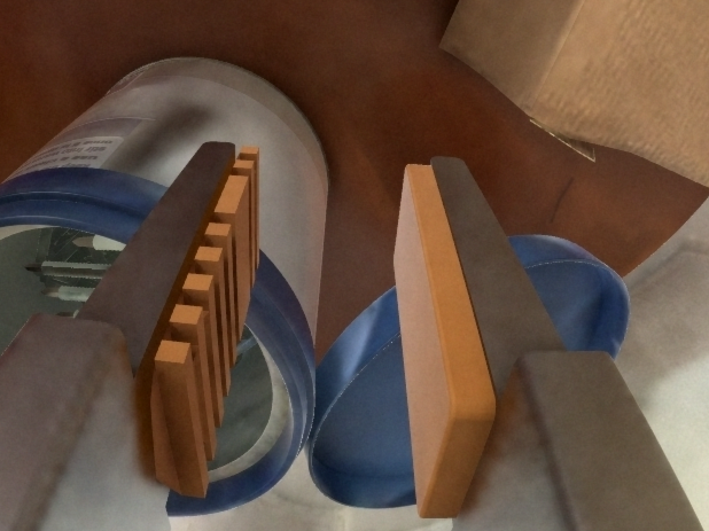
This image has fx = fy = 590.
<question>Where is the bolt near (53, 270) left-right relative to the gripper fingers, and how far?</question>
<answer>Roughly 12.1 cm left for the bolt near (53, 270).</answer>
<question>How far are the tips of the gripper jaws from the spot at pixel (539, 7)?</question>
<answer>Distance is 13.9 cm.</answer>
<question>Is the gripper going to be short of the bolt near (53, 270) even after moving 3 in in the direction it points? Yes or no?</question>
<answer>Yes.</answer>
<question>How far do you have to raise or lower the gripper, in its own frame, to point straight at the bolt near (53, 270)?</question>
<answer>You'd move 9.7 cm down.</answer>
